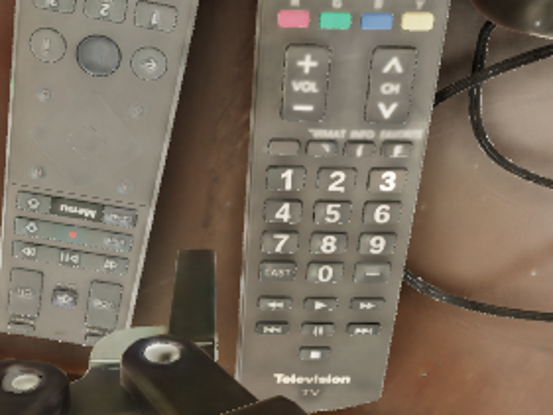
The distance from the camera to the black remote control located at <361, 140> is 24 centimeters.
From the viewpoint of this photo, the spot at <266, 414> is 9 centimeters away.
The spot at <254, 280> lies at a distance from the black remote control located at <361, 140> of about 6 centimeters.
